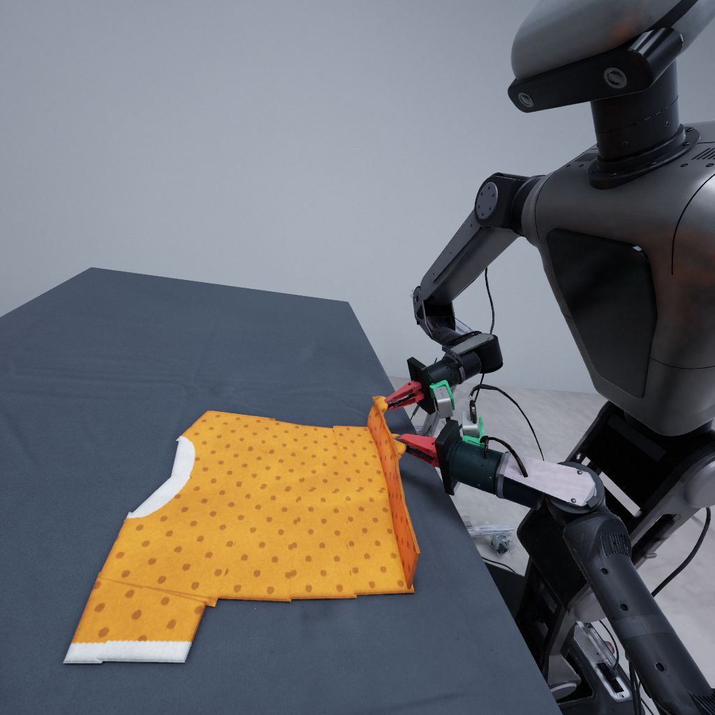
Of pixel (593, 382) and pixel (202, 292), the one farther from the camera is pixel (202, 292).
The distance of pixel (440, 292) from the wire at (663, 584) is about 70.5 cm.
Pixel (208, 640) lies at a distance from pixel (593, 382) of about 64.2 cm.
